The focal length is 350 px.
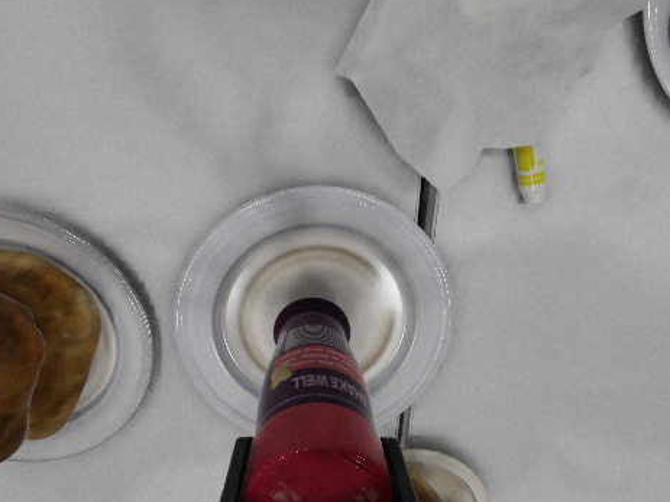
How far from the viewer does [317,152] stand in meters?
0.218

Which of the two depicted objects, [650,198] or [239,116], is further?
[650,198]

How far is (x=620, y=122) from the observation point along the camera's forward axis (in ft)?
0.773

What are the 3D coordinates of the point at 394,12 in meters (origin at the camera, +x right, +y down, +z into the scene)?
(0.029, -0.123, 0.181)

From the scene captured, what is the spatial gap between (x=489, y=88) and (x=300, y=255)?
0.479 ft

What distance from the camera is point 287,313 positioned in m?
0.212

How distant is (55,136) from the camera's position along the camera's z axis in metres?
0.198

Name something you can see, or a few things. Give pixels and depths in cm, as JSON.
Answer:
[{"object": "yellow striped pen", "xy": [531, 167], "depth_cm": 22.2}]

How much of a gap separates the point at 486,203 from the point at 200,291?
198 millimetres

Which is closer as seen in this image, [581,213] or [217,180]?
[217,180]

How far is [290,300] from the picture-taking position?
0.241 meters

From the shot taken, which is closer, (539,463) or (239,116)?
(239,116)

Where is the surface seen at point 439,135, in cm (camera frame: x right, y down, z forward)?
(5.6, -6.4, 19.7)

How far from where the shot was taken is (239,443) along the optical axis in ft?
0.405

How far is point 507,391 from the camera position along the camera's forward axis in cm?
28.3

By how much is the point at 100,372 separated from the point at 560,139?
0.348 metres

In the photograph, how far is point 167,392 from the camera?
0.252 metres
